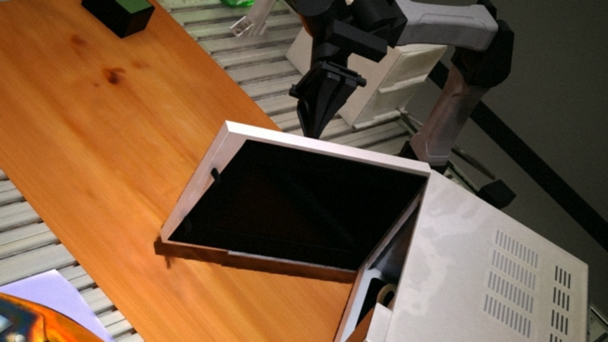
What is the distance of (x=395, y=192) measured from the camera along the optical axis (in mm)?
1643

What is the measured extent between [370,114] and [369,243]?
51.4 cm

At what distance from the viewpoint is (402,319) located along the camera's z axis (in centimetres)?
134.2

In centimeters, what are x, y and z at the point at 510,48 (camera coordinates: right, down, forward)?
(33.8, -20.1, 172.6)

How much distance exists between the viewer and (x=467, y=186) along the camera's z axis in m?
2.218

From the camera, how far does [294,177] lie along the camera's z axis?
156.2 cm

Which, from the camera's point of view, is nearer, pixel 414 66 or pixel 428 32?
pixel 428 32

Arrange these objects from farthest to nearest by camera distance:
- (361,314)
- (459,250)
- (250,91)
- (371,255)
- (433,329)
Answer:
(250,91) > (371,255) > (361,314) > (459,250) > (433,329)

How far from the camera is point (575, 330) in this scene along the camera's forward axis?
151.7 centimetres

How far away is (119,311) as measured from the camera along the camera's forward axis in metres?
1.492

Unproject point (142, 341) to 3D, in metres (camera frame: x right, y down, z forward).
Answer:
(-0.226, 0.239, 1.472)

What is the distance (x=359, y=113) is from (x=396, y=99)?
0.108 metres

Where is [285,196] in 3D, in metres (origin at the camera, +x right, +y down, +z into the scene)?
(-0.028, 0.038, 1.587)

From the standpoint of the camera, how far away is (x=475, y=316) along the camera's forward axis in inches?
56.01

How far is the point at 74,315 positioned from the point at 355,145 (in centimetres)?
83.3

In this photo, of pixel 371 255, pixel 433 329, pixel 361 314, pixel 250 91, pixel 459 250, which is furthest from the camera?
pixel 250 91

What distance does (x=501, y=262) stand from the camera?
155.1 cm

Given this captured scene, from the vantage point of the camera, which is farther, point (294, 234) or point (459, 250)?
point (294, 234)

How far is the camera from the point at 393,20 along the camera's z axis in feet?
5.267

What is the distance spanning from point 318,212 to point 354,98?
55.6cm

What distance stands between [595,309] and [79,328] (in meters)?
1.191

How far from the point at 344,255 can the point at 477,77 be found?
0.370 m

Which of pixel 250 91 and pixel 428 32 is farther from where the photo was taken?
pixel 250 91
